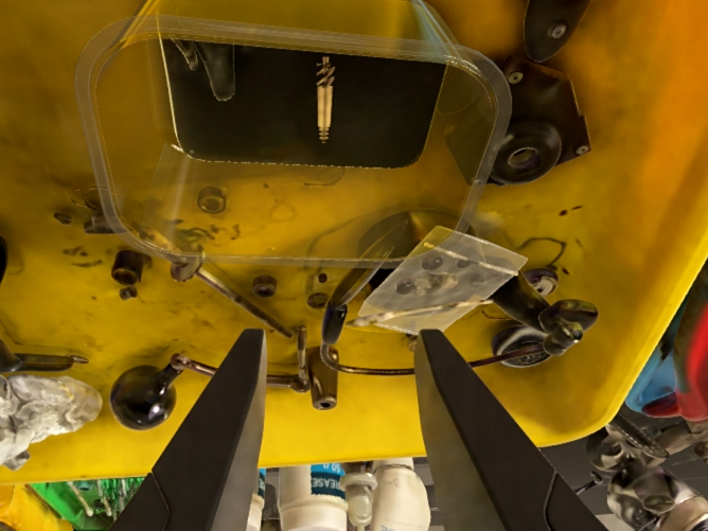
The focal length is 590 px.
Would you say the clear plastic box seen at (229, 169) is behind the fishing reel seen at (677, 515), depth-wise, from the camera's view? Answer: nope
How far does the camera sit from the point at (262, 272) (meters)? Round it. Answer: 0.26 m
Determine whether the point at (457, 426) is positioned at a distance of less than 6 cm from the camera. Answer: nope
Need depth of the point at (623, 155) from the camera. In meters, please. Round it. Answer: 0.22 m
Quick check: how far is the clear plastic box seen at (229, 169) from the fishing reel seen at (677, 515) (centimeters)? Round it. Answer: 33 cm
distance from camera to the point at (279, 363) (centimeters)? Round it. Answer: 33 cm
